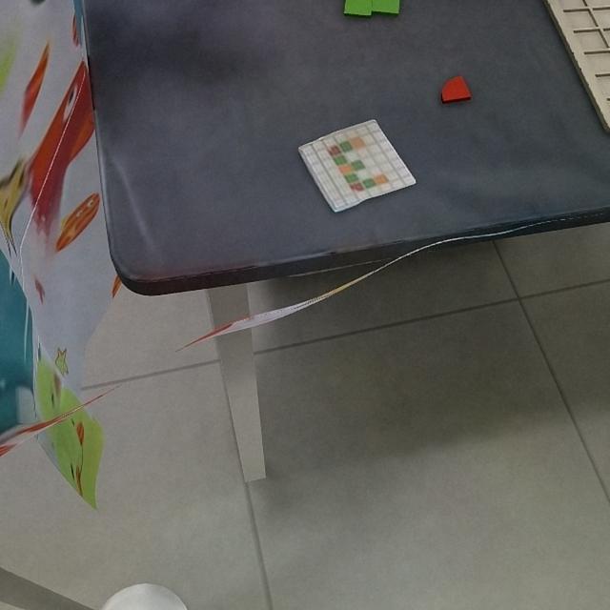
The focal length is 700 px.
what is distance of point (170, 295) to the camera
[mm] Leave out the unit.

1370

Can you tell me whether point (146, 422) or the red quarter-circle tile at (459, 89) is closer to the camera?

red quarter-circle tile at (459, 89)

Is point (603, 27) nearer the camera than point (412, 289) is?

yes

Give me the range from the camera to the pattern card at (357, 162). [mm] Leave out the unit.

583

Not the pixel distance, the real one: how far is point (491, 113) from the pattern card at (357, 162)? [mm] Leave out the unit.

135

Assess if point (230, 514) is at a larger distance from the camera than point (500, 161).

yes

